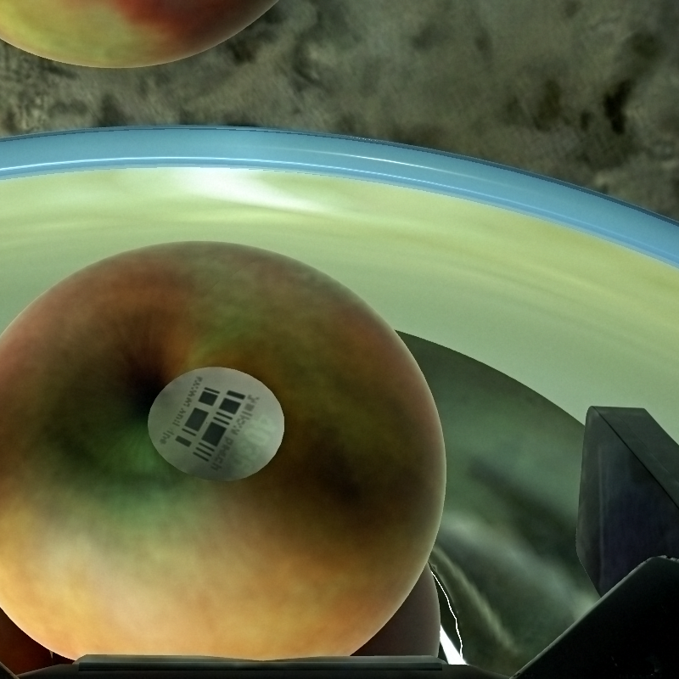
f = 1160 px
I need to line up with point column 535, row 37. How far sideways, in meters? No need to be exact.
0.05 m to the right
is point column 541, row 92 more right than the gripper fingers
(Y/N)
Y
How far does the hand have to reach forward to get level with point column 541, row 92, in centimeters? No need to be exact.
7 cm
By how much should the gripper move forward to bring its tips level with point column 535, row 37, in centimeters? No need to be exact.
7 cm
